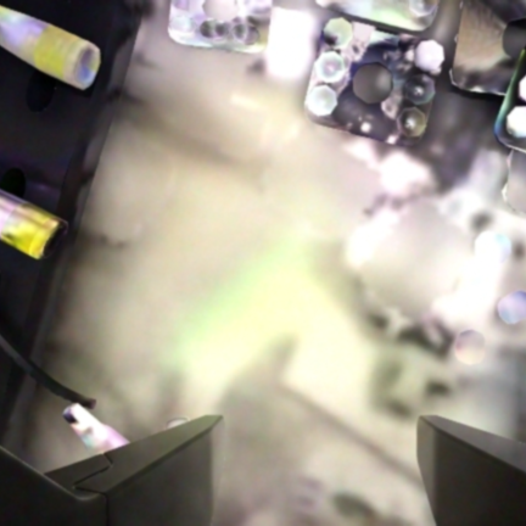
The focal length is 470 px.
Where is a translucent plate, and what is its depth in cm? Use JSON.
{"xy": [191, 22], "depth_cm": 16.4}
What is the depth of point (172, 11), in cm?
16.9
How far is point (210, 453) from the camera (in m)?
0.088
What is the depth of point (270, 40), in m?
0.171
